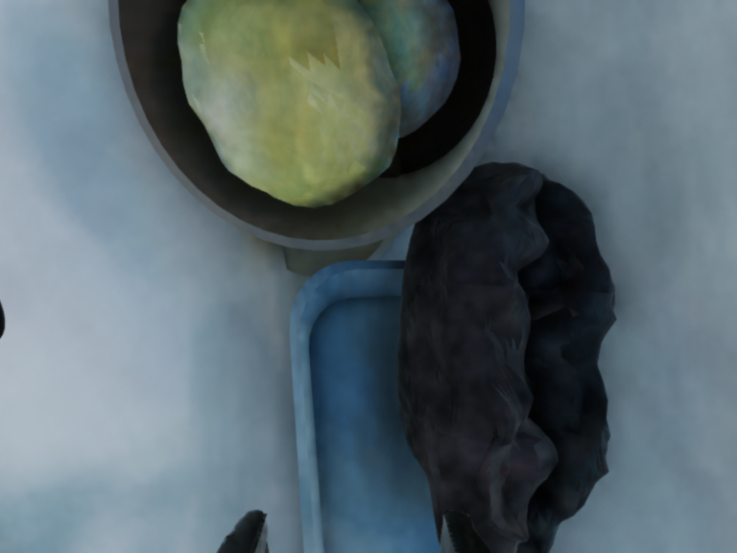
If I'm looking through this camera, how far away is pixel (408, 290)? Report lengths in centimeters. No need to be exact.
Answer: about 12 cm
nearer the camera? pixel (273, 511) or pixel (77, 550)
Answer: pixel (77, 550)
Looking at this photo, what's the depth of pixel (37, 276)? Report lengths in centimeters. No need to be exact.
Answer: about 13 cm
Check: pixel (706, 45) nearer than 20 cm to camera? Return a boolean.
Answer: true
